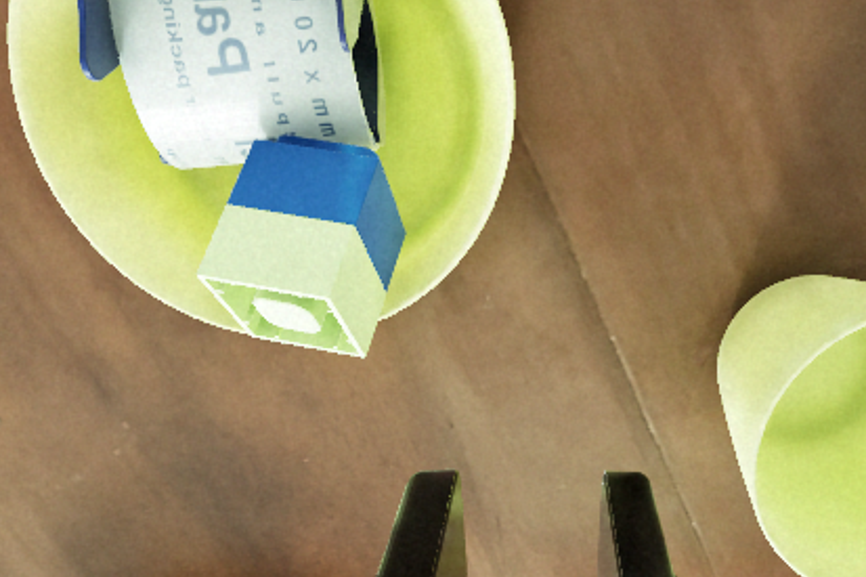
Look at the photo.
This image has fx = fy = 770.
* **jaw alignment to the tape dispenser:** left 6 centimetres and up 6 centimetres
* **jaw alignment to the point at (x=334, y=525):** left 7 centimetres and down 10 centimetres
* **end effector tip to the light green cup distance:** 18 centimetres
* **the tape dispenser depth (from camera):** 18 centimetres
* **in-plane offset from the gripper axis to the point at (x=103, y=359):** left 15 centimetres and down 3 centimetres
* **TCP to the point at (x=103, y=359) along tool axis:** 14 centimetres
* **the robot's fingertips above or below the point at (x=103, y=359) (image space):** below
